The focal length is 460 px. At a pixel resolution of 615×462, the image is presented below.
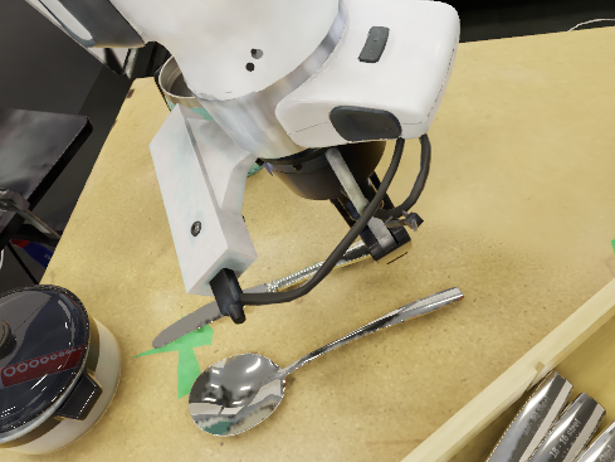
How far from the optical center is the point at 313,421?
342mm

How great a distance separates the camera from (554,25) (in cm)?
167.1

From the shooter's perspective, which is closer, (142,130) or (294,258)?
(294,258)

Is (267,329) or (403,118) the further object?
(267,329)

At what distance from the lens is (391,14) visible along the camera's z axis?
222mm

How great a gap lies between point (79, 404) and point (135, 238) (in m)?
0.198

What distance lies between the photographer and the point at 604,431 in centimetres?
19.6

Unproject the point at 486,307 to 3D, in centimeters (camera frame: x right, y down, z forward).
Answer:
(14.1, 6.1, 37.0)

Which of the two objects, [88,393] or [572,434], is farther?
[88,393]

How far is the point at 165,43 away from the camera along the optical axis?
203mm

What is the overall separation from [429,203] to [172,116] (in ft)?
0.810

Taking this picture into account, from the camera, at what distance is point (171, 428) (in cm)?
35.7

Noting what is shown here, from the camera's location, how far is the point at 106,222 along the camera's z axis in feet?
1.647

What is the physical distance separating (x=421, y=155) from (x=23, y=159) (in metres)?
0.565

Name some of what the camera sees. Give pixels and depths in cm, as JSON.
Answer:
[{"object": "metal spoon", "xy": [225, 405], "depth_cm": 35.6}, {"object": "pot lid", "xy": [35, 338], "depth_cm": 33.3}, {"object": "metal knife", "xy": [186, 326], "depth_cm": 40.4}]

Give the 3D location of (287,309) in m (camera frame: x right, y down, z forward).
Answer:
(-0.018, 0.069, 0.401)

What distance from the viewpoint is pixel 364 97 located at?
0.671 feet

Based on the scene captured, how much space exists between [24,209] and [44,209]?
127.7cm
